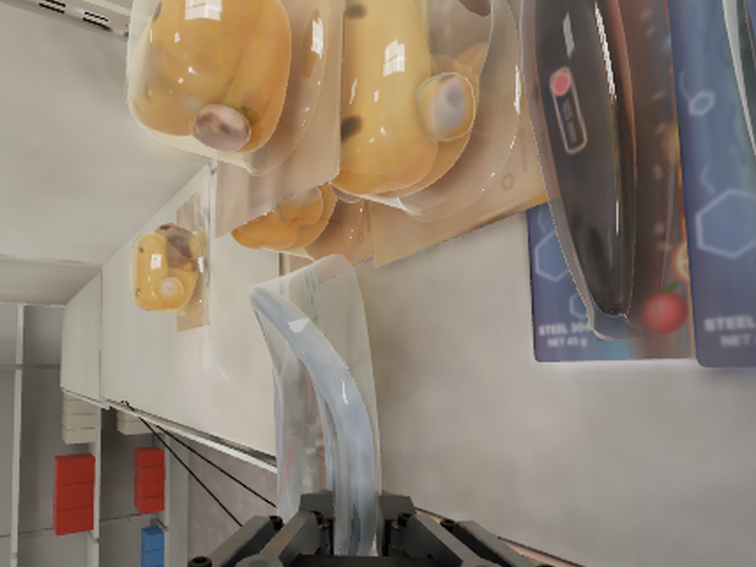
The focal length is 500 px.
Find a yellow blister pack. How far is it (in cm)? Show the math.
Location: (181, 271)
Endpoints: (131, 257), (209, 257)
Apparent span = 209 - 131 = 78 px
True span ≈ 8.7 cm
Depth = focal length × true span / apparent span = 500 × 8.7 / 78 = 55.8 cm
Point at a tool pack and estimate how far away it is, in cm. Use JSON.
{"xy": [640, 283], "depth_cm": 15.9}
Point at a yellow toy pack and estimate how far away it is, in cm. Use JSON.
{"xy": [246, 53], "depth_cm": 19.7}
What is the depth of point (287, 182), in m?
0.237
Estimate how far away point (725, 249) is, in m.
0.145
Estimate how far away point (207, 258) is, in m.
0.559
